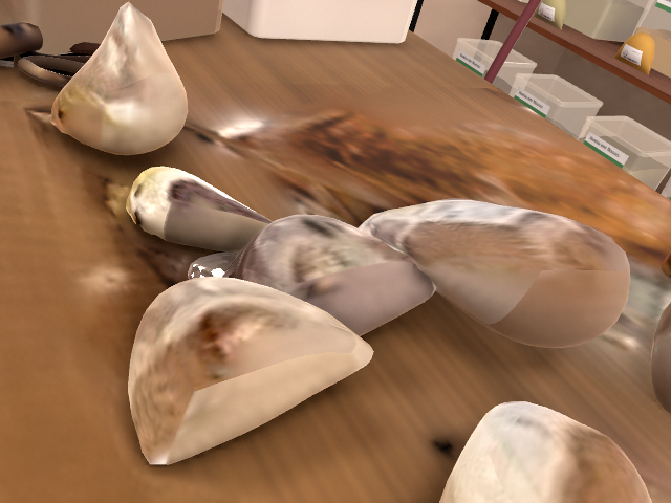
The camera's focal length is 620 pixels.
How far do you reckon the filled bag near (114, 106) is from the scissors near (33, 61)? Round it.
Answer:
Around 5 inches, point to point.
how much further back is the scissors near (33, 61) compared to the filled bag near (114, 106)
Round it.
Answer:
Just about 4 inches.
How far does the spot at pixel (232, 428) lie from the point of view of this shot? Round it.
Answer:
Estimated at 8 inches.
If I'm looking through this camera, how far away is the spot at pixel (348, 284)? Round it.
Answer:
I'd say 9 inches.
